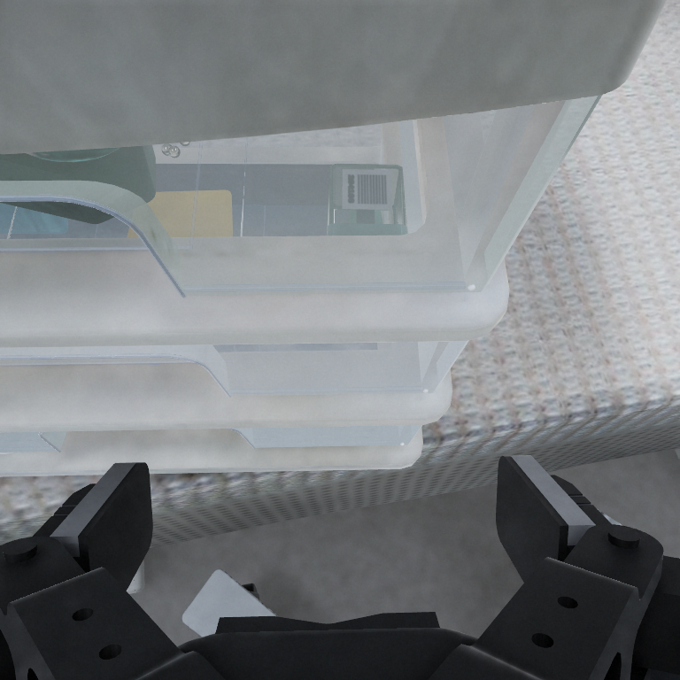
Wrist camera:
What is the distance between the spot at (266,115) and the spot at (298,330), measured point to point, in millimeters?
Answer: 59 millimetres
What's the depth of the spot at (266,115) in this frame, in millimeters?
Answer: 62 millimetres
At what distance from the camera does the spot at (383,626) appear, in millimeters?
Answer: 81 millimetres
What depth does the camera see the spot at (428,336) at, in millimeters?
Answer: 120 millimetres
